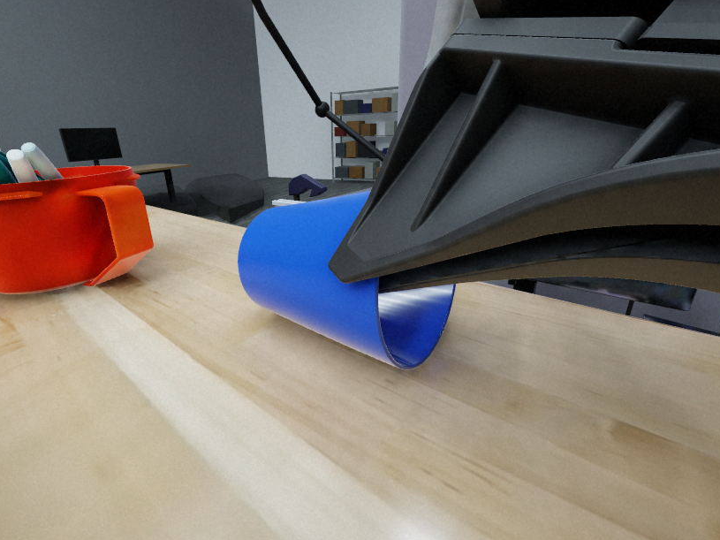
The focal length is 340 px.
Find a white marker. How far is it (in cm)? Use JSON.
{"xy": [28, 176], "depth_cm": 21.3}
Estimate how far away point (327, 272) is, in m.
0.14
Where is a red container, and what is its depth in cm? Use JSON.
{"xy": [83, 228], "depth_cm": 24.3}
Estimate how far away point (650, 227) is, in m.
0.08
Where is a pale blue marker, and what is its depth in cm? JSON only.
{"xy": [48, 175], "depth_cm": 22.0}
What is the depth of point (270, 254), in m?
0.16
